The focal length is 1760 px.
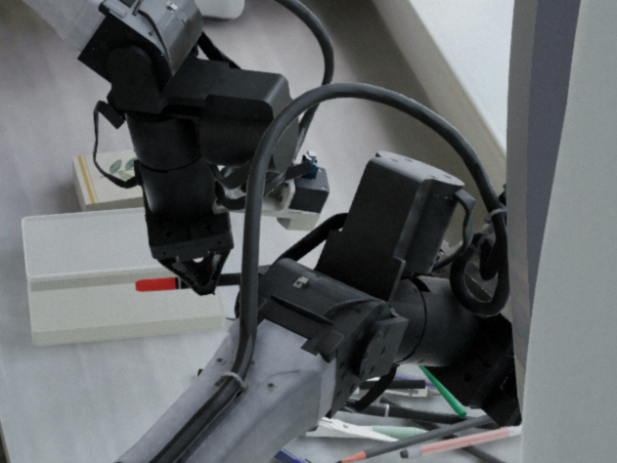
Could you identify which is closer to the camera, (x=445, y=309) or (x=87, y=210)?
(x=445, y=309)

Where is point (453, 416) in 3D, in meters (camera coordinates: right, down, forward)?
(0.119, 0.152, 1.446)

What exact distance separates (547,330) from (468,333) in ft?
1.286

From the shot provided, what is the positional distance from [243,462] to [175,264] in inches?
19.81

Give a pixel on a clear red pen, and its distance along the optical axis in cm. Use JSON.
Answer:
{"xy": [499, 435], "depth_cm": 143.9}

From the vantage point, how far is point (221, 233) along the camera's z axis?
1361mm

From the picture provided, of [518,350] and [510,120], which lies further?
[518,350]

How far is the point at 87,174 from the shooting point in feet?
5.343

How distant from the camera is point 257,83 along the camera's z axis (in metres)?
1.290

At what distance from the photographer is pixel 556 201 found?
69.5cm

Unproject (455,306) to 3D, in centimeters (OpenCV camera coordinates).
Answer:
(9.2, 4.7, 110.9)

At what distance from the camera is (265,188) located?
4.468 ft

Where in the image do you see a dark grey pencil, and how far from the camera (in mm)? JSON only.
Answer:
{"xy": [473, 423], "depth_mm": 1435}

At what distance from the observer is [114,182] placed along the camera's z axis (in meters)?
1.367

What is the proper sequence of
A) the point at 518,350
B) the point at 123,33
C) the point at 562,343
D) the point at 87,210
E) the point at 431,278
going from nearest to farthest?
the point at 562,343, the point at 518,350, the point at 431,278, the point at 123,33, the point at 87,210

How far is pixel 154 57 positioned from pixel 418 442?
1.278ft

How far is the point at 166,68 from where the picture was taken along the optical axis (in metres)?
1.263

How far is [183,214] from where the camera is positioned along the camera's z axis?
1.369 metres

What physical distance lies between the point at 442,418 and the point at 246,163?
301 mm
